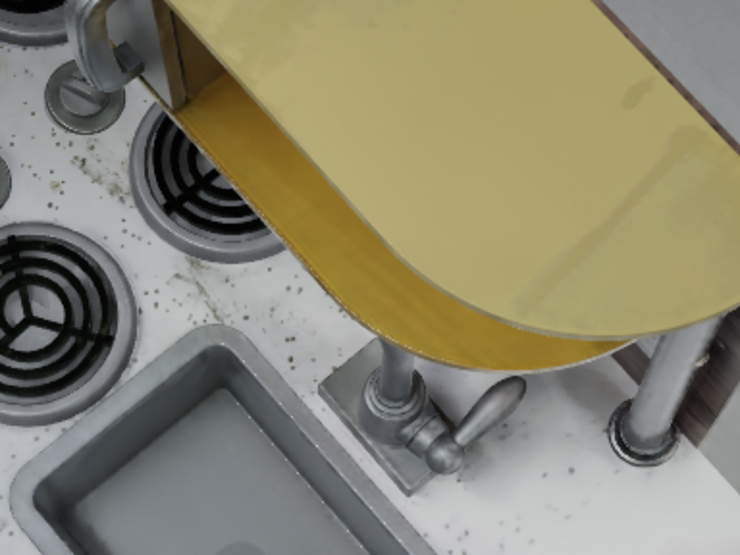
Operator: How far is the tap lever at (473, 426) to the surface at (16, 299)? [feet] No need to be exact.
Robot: 1
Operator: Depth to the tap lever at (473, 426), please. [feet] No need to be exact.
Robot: 5
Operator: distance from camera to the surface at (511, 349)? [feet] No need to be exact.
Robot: 4
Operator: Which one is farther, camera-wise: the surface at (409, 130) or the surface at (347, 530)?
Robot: surface at (347, 530)
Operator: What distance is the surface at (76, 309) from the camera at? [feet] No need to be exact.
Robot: 5
